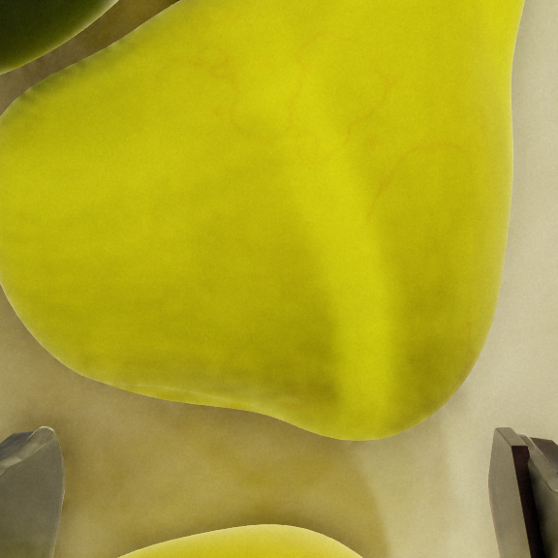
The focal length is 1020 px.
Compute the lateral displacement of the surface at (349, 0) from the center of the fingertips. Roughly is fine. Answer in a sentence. I'd say 1 centimeter to the right.
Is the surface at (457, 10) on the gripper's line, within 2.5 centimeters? no
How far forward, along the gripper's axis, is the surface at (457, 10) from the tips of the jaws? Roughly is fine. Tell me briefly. 2 centimeters in the pointing direction.
